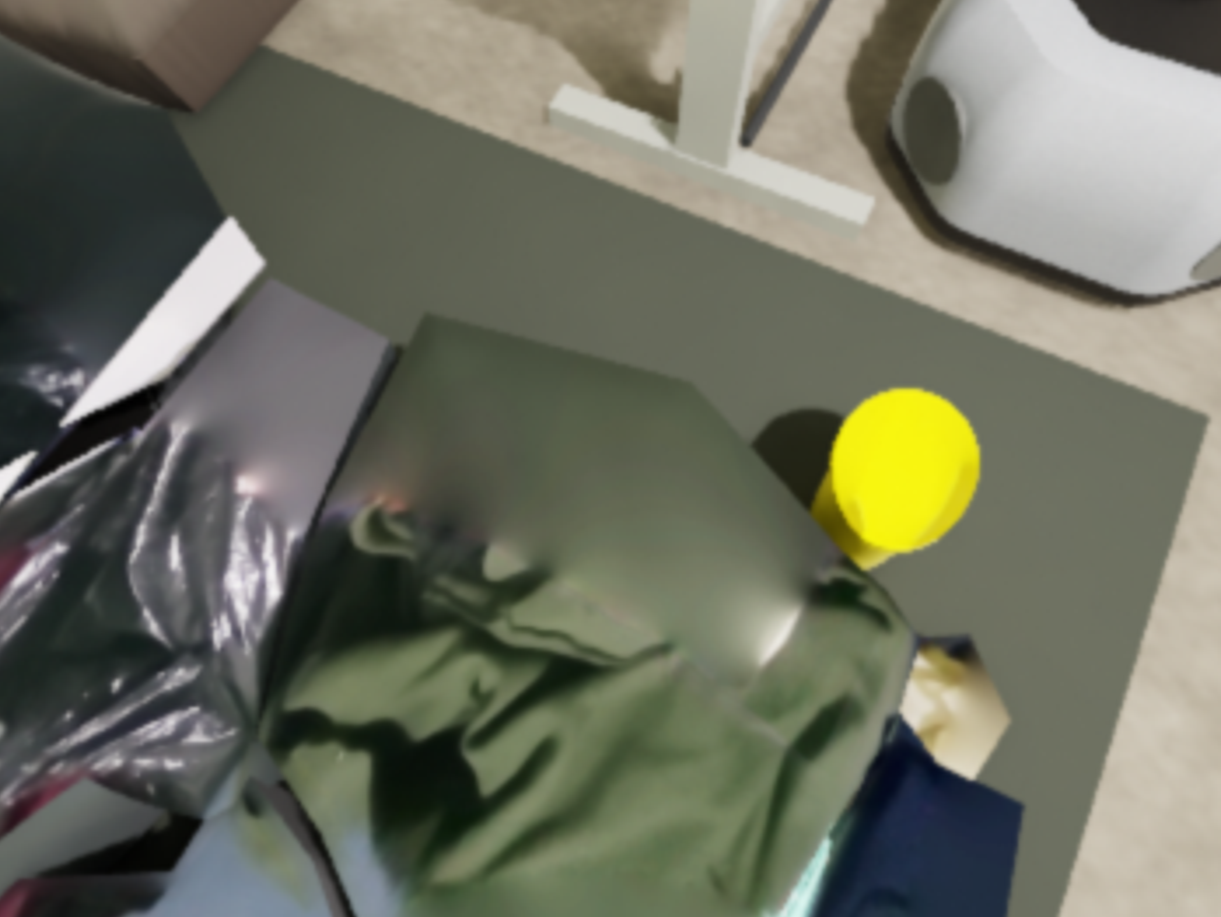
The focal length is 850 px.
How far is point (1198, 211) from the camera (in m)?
0.973
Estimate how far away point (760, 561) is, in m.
0.819
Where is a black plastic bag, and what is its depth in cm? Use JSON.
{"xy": [40, 719], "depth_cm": 75.3}
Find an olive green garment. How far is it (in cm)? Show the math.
Pixel: (547, 547)
Opposite edges: (294, 605), (804, 873)
Span in pixels = sqrt((804 - 294)**2 + (873 - 605)**2) = 576 px
Physical span ~ 52.4 cm
Depth = focal length * physical span / span in pixels = 850 * 52.4 / 576 = 77.3 cm
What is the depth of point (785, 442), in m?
1.119
